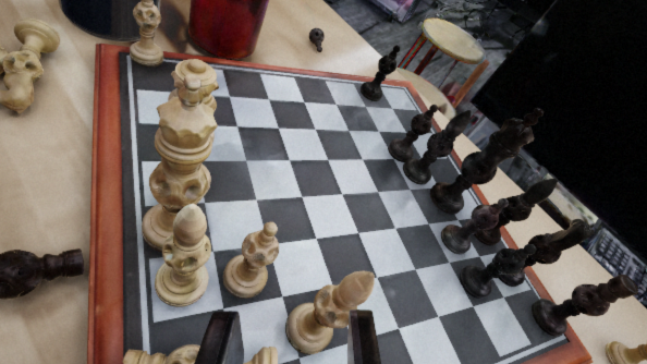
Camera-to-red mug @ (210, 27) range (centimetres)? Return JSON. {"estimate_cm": 37.8}
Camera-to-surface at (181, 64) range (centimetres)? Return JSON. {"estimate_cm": 19.3}
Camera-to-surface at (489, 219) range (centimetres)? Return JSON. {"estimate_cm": 29.5}
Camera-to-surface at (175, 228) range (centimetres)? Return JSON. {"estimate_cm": 16.7}
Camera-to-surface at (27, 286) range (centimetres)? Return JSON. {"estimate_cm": 19.6}
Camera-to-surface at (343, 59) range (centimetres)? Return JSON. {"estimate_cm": 50.7}
